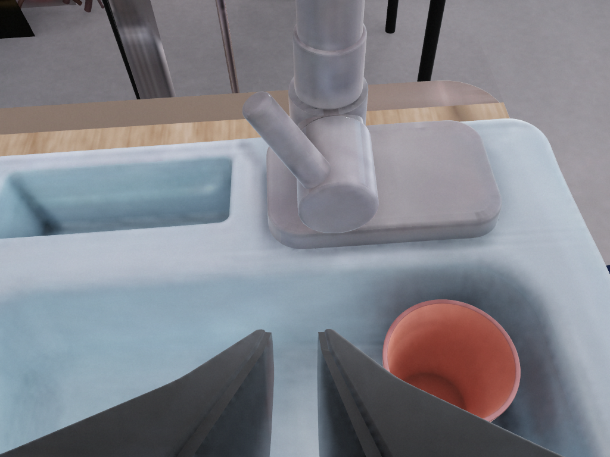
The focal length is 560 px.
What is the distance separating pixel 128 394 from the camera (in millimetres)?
232

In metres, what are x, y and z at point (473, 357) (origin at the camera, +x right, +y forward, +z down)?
(0.063, 0.210, 0.048)

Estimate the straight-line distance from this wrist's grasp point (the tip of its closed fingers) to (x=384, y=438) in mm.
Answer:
59

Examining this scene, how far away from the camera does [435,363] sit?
0.226m

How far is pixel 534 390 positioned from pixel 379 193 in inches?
3.52

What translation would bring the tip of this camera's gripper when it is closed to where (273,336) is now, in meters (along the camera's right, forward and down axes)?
(-0.011, 0.136, 0.024)

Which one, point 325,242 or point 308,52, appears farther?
point 325,242

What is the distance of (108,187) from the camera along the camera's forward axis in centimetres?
24.6

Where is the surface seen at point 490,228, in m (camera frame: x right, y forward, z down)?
(0.068, 0.207, 0.000)

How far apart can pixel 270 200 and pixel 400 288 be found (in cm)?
6.0

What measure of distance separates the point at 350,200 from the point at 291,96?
44 millimetres

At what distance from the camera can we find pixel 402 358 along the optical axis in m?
0.217

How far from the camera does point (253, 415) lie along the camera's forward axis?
0.215 ft

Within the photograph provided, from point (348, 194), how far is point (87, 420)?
12.8 centimetres

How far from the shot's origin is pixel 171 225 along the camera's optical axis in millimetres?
262

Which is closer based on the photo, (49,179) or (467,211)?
(467,211)

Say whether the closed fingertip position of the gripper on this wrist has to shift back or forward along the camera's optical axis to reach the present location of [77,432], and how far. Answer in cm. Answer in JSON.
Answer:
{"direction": "back", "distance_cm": 5.7}

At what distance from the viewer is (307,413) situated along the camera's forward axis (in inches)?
8.89

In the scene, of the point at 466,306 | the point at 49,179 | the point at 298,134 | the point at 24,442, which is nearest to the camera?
the point at 298,134

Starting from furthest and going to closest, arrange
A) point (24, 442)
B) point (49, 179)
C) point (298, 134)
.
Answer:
point (49, 179), point (24, 442), point (298, 134)

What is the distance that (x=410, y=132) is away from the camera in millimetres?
227

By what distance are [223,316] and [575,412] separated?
0.416ft

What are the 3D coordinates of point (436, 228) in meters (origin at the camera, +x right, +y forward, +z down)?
(0.047, 0.201, 0.000)

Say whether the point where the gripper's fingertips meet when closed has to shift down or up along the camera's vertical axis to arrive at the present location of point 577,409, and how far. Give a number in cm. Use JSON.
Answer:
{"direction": "down", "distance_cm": 3.5}

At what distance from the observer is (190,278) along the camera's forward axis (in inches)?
8.07

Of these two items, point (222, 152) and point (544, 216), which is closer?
point (544, 216)
